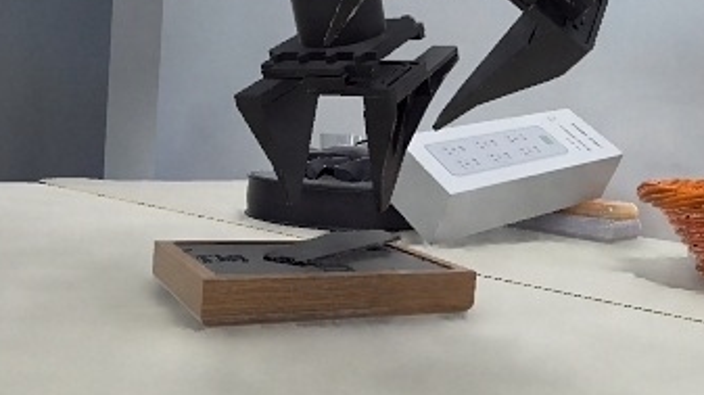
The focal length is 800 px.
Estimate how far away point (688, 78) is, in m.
0.968
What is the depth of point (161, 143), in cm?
163.0
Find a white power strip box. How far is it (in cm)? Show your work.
Pixel: (567, 149)
Endpoints: (491, 121), (519, 221)
Size in pixels = sqrt((519 - 491)**2 + (221 - 121)**2) = 104 px
Actual size ~ 11.2 cm
Distance = focal length * actual size / size in pixels = 800 * 11.2 / 104 = 86.2 cm
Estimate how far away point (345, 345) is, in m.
0.410
